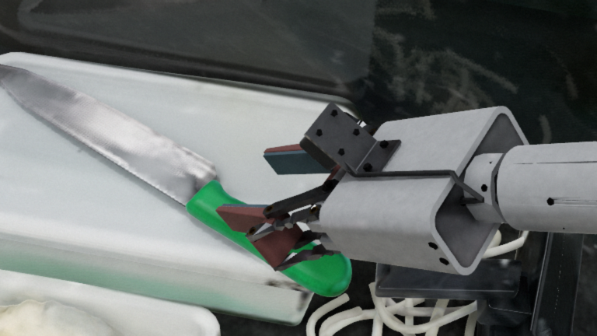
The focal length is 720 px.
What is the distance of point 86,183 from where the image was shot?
576 millimetres

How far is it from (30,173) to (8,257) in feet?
0.29

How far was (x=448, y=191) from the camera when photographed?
13.31 inches

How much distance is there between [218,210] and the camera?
0.49 meters

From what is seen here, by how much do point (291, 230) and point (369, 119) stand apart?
25.9cm

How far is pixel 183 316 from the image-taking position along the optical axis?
563mm

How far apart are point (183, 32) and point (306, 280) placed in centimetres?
24.6

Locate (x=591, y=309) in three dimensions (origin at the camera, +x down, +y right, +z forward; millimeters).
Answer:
(134, 278, 684)

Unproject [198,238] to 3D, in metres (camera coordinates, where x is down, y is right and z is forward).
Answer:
(0.054, -0.077, 0.555)

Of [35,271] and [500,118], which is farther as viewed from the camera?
[35,271]

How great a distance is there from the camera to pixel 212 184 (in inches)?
21.93

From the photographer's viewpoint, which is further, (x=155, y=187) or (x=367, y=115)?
(x=367, y=115)

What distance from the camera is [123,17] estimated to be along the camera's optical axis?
618 mm

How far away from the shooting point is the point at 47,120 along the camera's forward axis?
0.60m

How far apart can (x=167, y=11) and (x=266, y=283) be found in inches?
9.52

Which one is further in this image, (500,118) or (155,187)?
(155,187)

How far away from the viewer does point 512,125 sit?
372 mm

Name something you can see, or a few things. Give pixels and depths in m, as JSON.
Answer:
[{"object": "kitchen knife", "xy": [156, 162], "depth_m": 0.580}]
